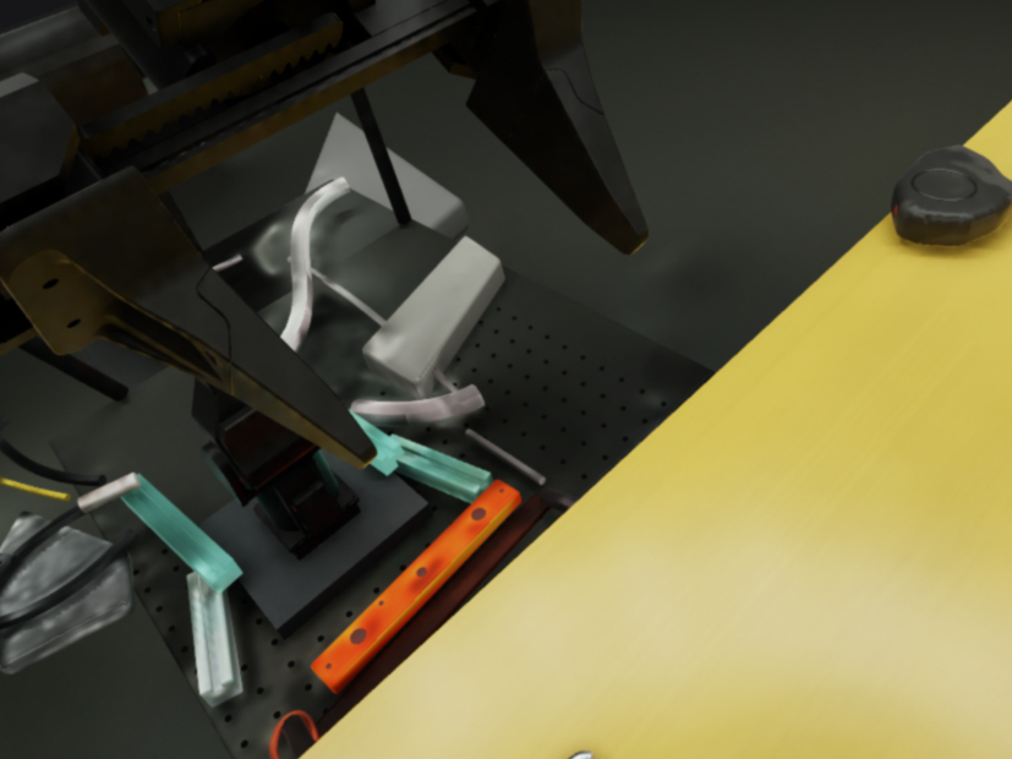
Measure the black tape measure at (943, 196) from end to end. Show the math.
Real size ≈ 8.2 cm
Edges: (910, 166), (987, 235)
Apparent size = √((987 − 910)² + (235 − 166)²) = 103 px
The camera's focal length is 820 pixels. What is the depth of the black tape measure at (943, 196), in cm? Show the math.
Depth = focal length × real size / apparent size = 820 × 8.2 / 103 = 65.3 cm
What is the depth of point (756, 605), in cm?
42.1
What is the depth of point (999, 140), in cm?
71.0
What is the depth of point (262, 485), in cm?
59.4
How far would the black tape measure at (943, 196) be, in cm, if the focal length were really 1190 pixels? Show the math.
Depth = focal length × real size / apparent size = 1190 × 8.2 / 103 = 94.7 cm
